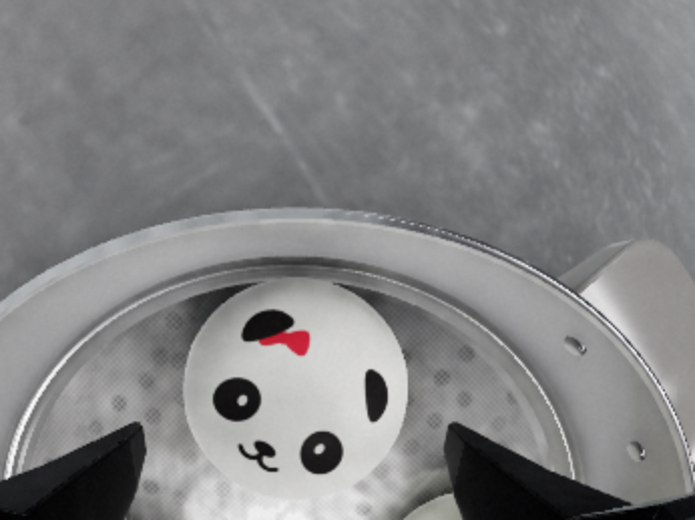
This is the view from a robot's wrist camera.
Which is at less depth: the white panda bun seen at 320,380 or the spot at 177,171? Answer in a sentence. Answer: Pretty sure it's the white panda bun seen at 320,380.
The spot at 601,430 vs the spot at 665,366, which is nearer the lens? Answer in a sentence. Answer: The nearer one is the spot at 665,366.
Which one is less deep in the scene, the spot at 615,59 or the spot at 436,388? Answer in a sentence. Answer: Pretty sure it's the spot at 436,388.
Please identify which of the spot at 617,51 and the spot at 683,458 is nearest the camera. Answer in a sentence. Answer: The spot at 683,458 is the nearer one.
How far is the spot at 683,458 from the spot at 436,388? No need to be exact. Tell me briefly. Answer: Estimated: 4in.
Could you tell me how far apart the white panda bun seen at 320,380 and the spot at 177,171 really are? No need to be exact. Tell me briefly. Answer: approx 4in
